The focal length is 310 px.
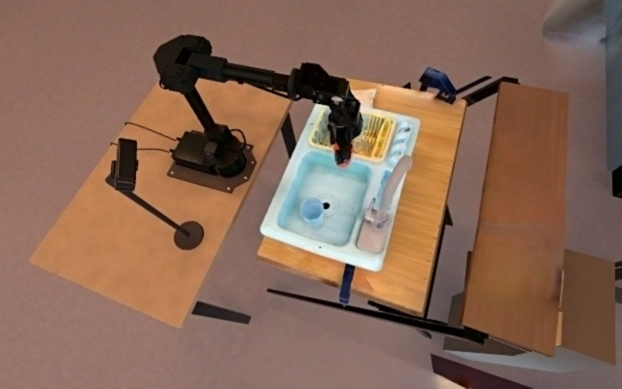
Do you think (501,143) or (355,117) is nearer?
(355,117)

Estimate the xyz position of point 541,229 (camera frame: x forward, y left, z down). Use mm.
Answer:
(618, -459, 69)

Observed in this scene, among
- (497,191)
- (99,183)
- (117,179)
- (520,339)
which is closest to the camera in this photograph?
(117,179)

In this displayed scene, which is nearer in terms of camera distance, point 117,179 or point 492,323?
point 117,179

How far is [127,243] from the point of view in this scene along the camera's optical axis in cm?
80.0

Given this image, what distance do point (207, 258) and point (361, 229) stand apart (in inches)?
15.20

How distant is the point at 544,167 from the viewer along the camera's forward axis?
67.3 cm

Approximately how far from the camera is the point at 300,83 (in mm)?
486

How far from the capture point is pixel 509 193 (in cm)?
65.6

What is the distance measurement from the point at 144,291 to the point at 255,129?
513 millimetres

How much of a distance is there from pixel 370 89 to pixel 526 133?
403 mm

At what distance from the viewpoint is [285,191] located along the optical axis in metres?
0.703

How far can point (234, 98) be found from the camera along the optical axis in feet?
3.210

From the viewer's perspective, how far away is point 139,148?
3.050ft

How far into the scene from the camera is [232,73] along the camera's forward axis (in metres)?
0.510

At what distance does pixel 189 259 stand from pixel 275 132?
41.8 cm

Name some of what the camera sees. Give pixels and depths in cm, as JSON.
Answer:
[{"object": "light blue cup", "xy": [309, 206], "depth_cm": 70.3}, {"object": "toy sink", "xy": [362, 192], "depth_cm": 74.7}, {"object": "yellow dish rack", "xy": [378, 148], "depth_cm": 76.7}]

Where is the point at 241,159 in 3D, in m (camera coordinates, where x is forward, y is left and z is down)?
(0.831, 0.186, -0.095)
